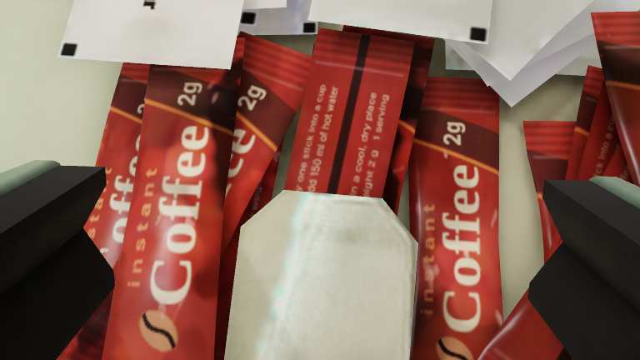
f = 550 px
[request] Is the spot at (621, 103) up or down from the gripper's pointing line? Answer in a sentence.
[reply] It's up.
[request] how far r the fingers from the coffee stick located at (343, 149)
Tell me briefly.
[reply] Around 3.3 centimetres, I'd say.
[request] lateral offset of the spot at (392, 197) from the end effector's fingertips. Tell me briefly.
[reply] About 1.7 centimetres to the right, I think.
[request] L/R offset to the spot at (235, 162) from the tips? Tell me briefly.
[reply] Something like 2.2 centimetres to the left.
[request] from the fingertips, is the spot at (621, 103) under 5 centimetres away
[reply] no
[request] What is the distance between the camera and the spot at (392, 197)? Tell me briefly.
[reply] 13.4 centimetres from the camera.
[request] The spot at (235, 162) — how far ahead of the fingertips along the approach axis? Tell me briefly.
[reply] About 3.8 centimetres along the axis.
